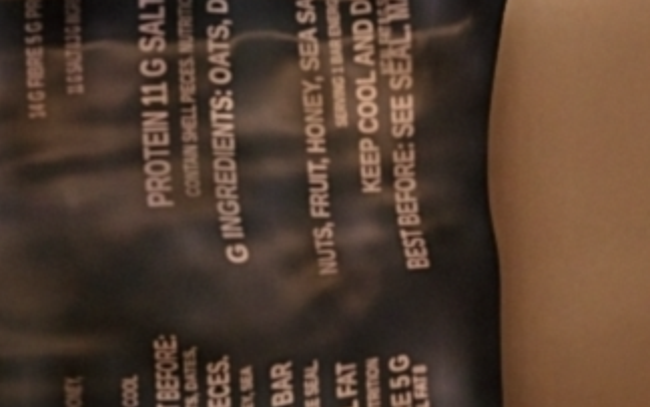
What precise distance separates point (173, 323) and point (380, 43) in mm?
34

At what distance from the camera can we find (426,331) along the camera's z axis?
0.102m

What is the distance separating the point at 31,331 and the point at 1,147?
0.018m

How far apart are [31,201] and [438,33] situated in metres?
0.042

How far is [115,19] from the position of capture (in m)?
0.099

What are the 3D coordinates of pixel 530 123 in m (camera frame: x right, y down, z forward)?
(0.023, -0.009, 0.116)

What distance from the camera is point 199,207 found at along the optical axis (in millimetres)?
99

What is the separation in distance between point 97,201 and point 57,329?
0.013 meters

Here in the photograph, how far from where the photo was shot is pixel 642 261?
0.384 ft

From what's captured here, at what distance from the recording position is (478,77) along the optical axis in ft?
0.336

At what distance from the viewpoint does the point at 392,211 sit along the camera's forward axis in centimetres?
10.1

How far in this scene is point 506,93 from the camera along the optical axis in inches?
4.56

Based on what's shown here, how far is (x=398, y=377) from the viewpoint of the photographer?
0.332 feet

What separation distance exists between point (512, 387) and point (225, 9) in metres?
0.052

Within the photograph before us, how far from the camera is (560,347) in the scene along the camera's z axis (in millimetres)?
116

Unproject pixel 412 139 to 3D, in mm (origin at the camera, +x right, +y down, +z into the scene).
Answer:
(8, -6, 101)

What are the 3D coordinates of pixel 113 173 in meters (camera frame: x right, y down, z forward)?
(-0.020, -0.003, 0.098)
